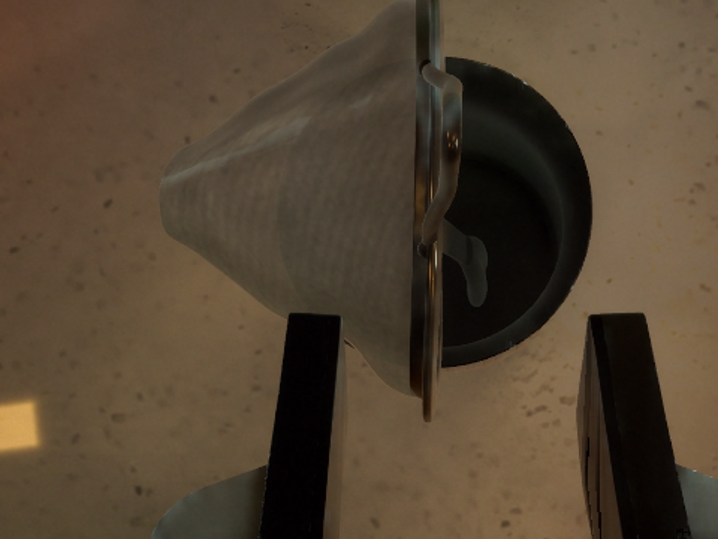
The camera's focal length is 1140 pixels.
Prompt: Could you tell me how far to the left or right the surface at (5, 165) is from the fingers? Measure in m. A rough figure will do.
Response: Left 0.17 meters.

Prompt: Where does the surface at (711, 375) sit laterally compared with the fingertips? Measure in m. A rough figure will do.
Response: Right 0.10 meters.

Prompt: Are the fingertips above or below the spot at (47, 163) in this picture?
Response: Below.

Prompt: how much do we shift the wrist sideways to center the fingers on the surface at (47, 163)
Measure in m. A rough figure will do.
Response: Left 0.16 meters.

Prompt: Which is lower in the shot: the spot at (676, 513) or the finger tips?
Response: The spot at (676, 513).

